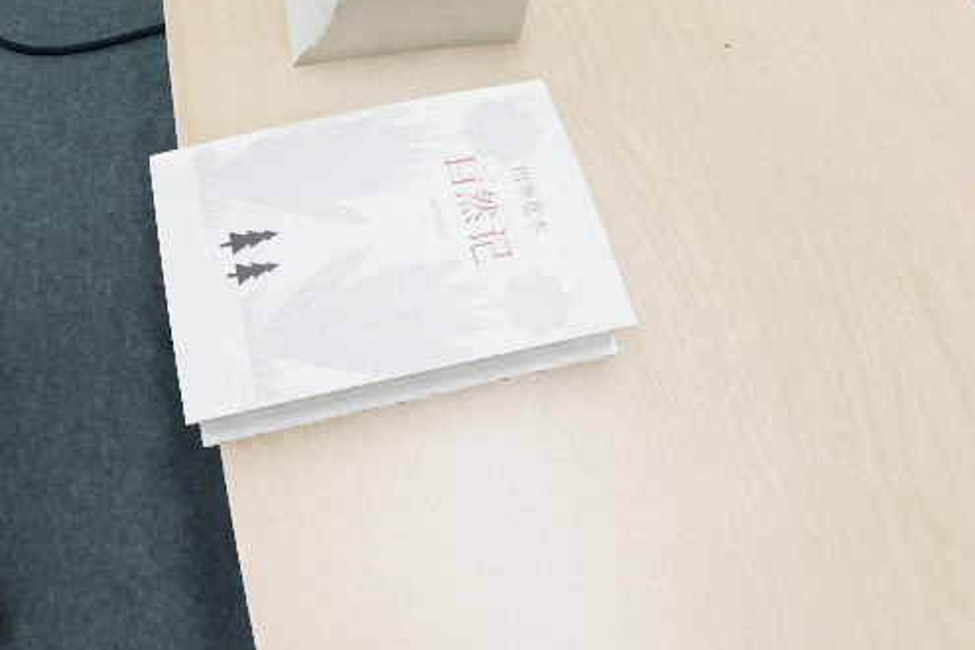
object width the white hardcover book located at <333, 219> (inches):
8
